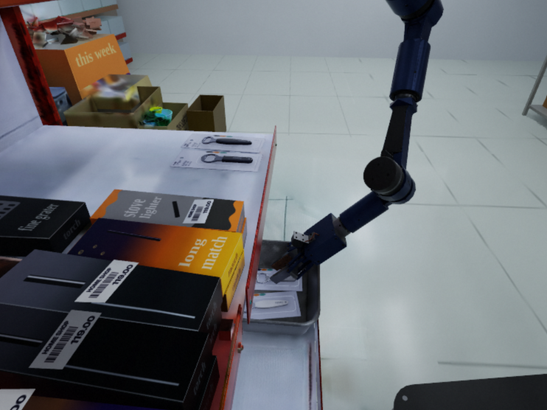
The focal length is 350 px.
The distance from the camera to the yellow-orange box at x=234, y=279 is 38.5 cm.
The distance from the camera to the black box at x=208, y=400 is 28.1 cm.
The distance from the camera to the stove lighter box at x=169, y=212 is 43.0 cm.
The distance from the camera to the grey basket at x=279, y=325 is 67.1 cm.
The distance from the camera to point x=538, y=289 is 163.3 cm.
